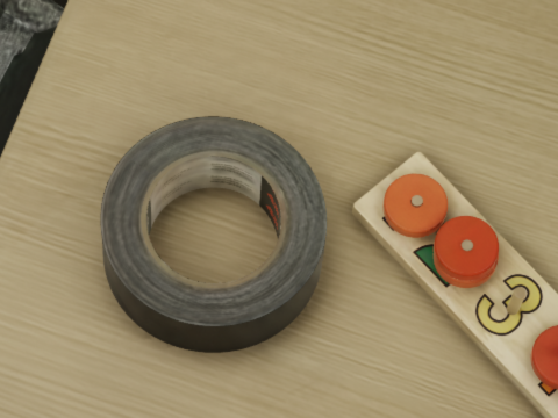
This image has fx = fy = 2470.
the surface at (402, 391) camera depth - 1.40 metres
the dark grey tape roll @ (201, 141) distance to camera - 1.40 metres
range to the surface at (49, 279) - 1.42 metres
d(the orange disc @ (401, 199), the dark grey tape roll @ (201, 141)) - 0.12 metres
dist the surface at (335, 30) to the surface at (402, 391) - 0.23 metres
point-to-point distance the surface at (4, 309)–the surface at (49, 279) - 0.03 metres
